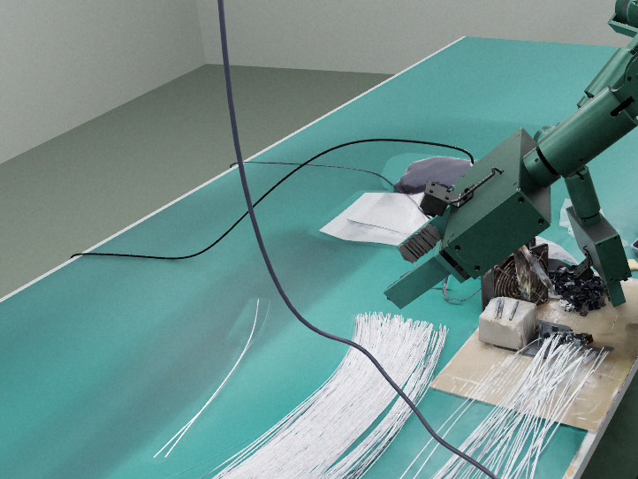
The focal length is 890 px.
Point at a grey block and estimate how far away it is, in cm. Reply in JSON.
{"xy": [507, 338], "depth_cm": 148.3}
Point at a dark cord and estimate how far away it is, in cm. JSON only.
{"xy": [239, 159], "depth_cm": 108.6}
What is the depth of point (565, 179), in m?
1.470
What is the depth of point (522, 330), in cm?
147.6
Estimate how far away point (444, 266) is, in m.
0.802
